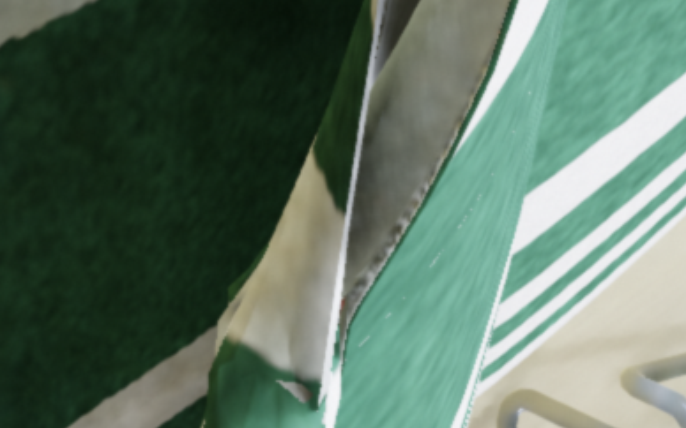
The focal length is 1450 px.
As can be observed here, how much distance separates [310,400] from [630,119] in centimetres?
12.0

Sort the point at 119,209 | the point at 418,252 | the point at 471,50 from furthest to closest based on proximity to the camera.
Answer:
the point at 119,209 → the point at 418,252 → the point at 471,50

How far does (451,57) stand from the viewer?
7.7 cm

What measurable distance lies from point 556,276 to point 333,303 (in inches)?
5.27

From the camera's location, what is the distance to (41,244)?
0.137 metres

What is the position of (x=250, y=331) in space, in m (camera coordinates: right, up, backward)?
(-0.005, -0.007, -0.084)

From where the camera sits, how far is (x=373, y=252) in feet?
0.282

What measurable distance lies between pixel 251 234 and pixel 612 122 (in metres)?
0.056

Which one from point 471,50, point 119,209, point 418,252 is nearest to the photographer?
point 471,50

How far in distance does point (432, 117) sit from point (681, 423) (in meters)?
0.169

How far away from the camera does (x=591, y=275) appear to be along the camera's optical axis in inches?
8.77

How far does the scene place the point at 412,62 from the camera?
79 mm

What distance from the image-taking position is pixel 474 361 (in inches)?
6.45

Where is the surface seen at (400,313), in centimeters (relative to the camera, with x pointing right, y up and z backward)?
(0.5, -0.8, -12.2)

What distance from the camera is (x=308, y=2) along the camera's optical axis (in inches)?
5.66

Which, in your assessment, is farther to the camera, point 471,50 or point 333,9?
point 333,9

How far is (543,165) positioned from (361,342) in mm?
72

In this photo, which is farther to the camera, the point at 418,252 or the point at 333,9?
the point at 333,9

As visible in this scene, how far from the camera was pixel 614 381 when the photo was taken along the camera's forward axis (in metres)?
0.302

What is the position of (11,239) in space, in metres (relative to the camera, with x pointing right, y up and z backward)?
(-0.031, -0.002, -0.133)

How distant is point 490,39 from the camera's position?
74mm

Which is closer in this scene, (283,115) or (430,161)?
(430,161)
